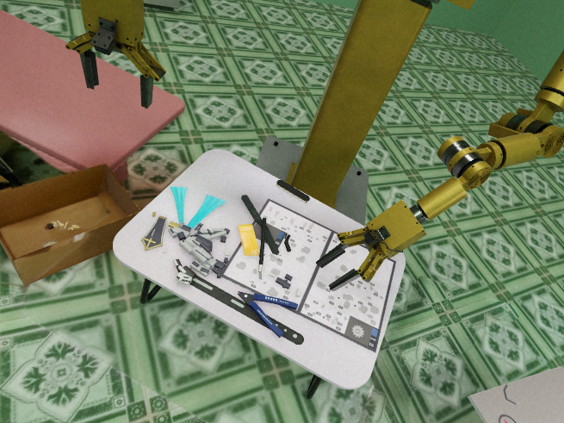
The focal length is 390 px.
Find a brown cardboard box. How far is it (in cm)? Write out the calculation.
Location: (19, 234)
Opposite edges: (49, 179), (83, 260)
Size in the image = sqrt((83 - 49)^2 + (260 - 179)^2) = 88 px
Physical size: about 23.6 cm
Depth = focal length * physical size / size in the image = 390 * 23.6 / 88 = 104.6 cm
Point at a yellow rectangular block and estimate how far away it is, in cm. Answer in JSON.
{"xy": [253, 248], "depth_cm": 88.7}
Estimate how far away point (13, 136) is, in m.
1.207
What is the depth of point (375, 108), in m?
1.088
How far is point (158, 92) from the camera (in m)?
1.509
